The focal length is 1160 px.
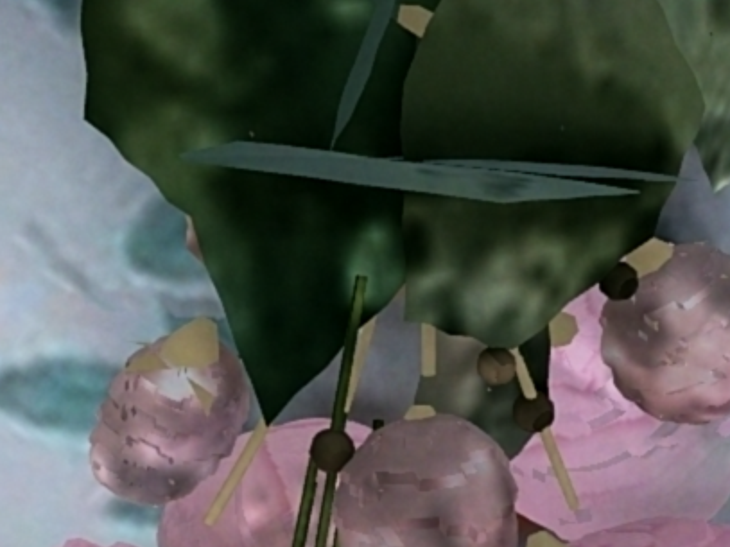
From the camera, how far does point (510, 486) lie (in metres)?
0.163

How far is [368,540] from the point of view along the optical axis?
161 mm

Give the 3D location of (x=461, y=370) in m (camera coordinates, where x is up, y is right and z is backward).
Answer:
(-0.016, 0.016, -0.187)

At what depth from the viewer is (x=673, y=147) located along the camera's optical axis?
17.9 centimetres

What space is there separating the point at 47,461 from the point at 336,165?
14.5 centimetres

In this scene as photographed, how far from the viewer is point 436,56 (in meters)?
0.161

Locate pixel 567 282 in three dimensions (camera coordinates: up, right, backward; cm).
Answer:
(-0.1, 3.0, -17.4)

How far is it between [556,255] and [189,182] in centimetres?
5.5

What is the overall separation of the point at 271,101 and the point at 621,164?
0.053 metres

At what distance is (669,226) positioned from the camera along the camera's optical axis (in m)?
0.243

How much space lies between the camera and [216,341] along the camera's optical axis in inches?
6.98

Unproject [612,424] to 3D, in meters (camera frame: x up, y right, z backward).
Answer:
(-0.027, 0.044, -0.205)

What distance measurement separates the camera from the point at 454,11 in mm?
161

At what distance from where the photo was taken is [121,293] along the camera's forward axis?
25.5 centimetres

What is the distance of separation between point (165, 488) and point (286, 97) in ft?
0.203

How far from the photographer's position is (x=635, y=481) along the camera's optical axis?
0.204 meters

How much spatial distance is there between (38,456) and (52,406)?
13mm
